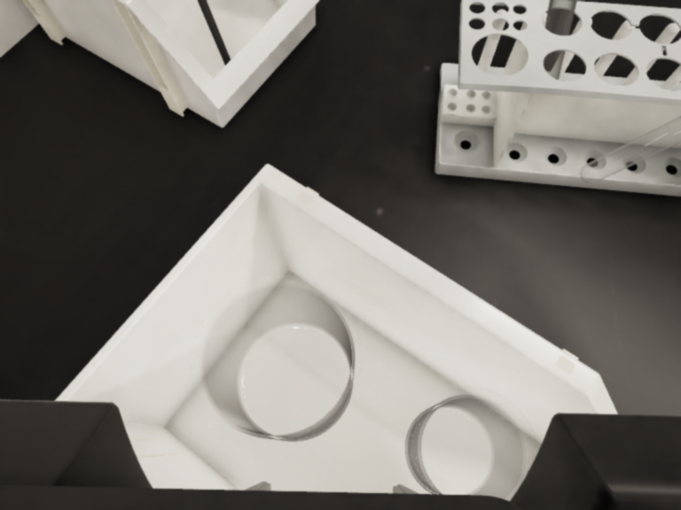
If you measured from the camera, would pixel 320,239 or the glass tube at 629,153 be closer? Pixel 320,239.
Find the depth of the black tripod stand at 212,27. About 0.344 meters.
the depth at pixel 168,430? About 0.294 meters.
